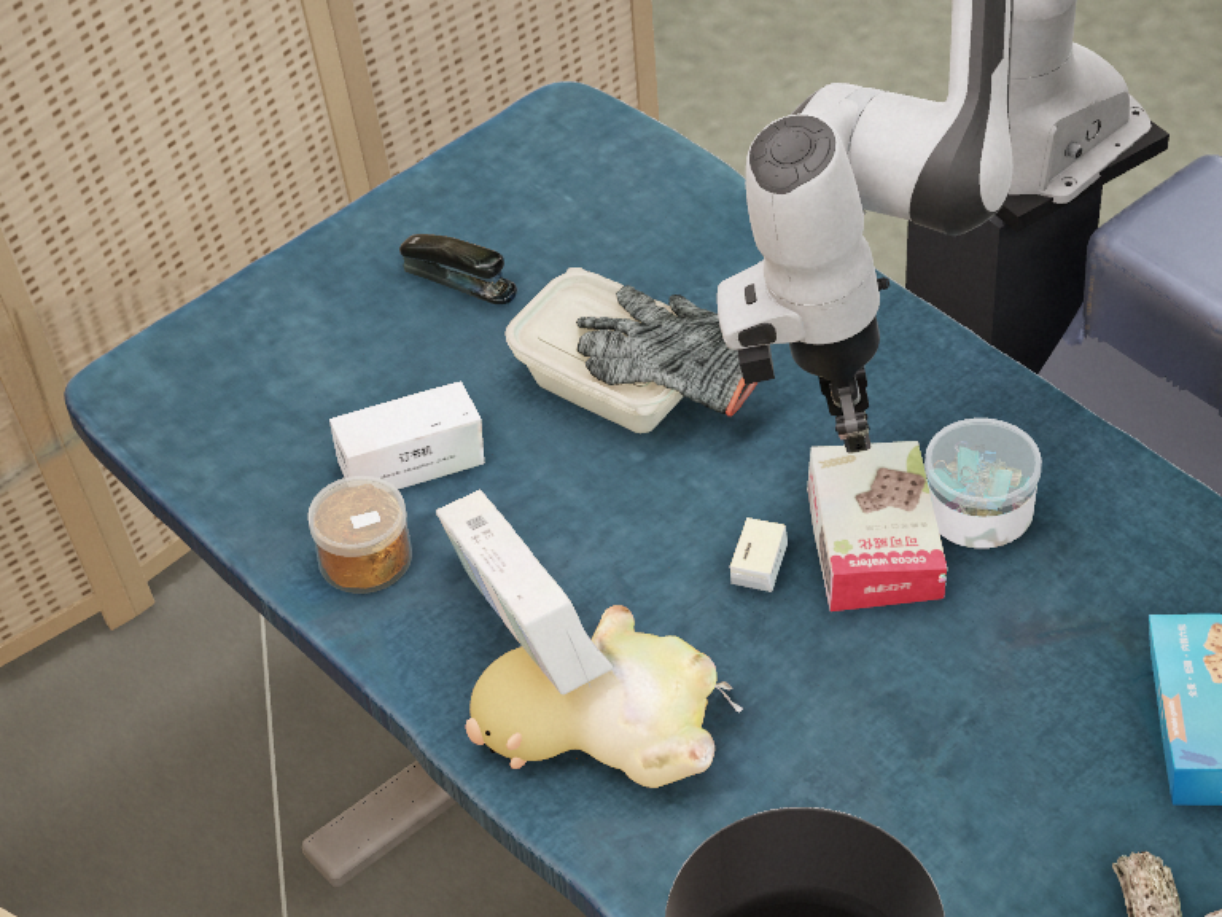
<question>Checking: how far is the white box seen at [435, 448] from my camera right now? A rough figure will do.</question>
<answer>Estimated at 2.3 m.</answer>
<question>Say the depth of the yellow plush pig seen at [511, 696]. A rough figure will do.</question>
<answer>It's roughly 2.1 m from the lens.</answer>
<question>How far off is the container seen at [607, 409] from whoever took this picture? A rough figure will do.</question>
<answer>That's 2.3 m.</answer>
